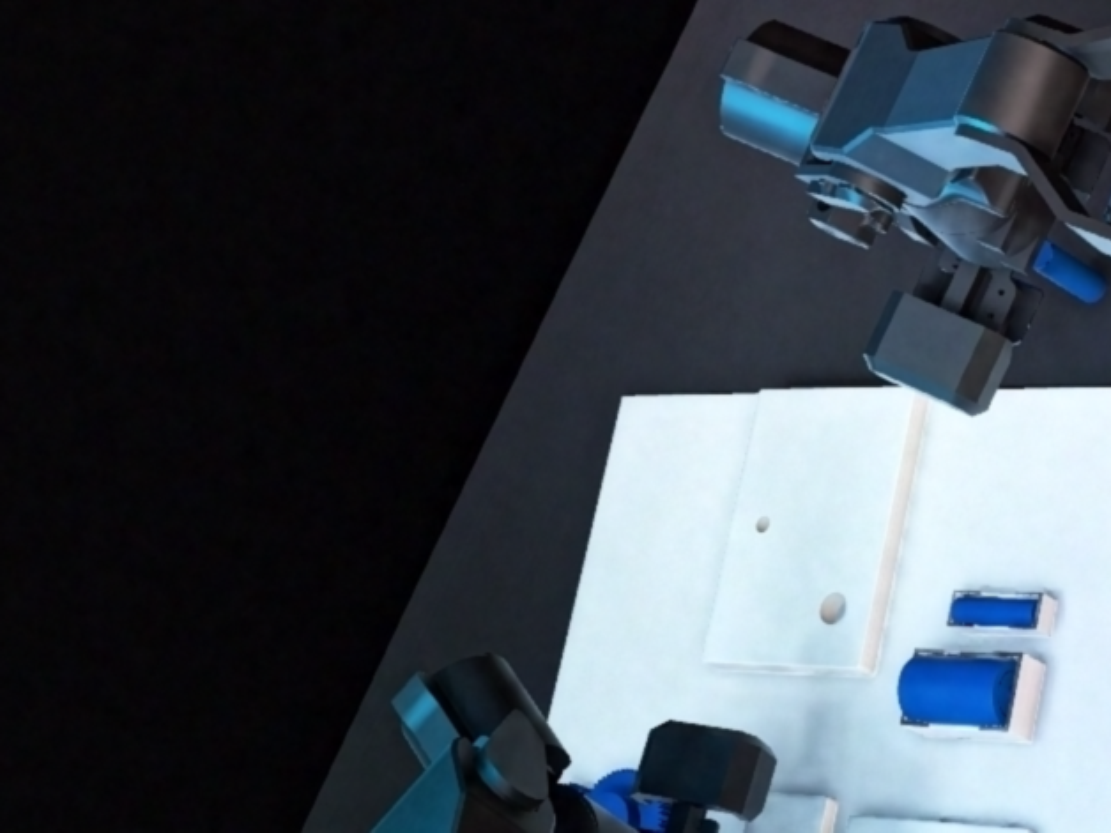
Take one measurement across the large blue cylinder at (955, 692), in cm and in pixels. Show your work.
Actual size ~ 3.3 cm
Edge pixels: (954, 724), (958, 656)
Apparent size = sqrt((958 - 954)**2 + (724 - 656)**2) = 68 px
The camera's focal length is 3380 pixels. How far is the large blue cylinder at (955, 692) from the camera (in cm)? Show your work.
Depth = focal length * actual size / apparent size = 3380 * 3.3 / 68 = 164.0 cm
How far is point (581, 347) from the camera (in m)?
1.918
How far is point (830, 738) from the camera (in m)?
1.698
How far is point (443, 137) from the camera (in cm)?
231.7
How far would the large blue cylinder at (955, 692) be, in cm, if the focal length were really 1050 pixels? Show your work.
Depth = focal length * actual size / apparent size = 1050 * 3.3 / 68 = 51.0 cm
